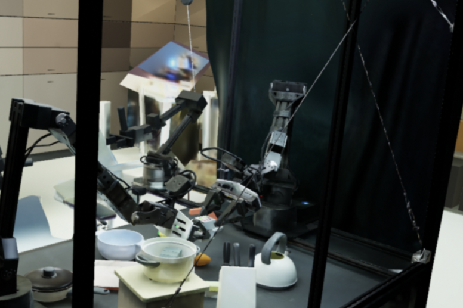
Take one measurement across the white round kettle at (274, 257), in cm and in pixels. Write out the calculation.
Actual size ≈ 13.3 cm
Edge pixels: (272, 235), (277, 290)
Apparent size = √((277 - 272)² + (290 - 235)²) = 55 px
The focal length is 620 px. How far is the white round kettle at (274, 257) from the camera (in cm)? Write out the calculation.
Distance from the camera = focal length · actual size / apparent size = 620 · 13.3 / 55 = 149.9 cm
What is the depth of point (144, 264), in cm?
123.1
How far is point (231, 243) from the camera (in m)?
1.791
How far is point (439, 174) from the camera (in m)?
1.658
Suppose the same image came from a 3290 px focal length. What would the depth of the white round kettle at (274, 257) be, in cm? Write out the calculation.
Distance from the camera = focal length · actual size / apparent size = 3290 · 13.3 / 55 = 795.6 cm
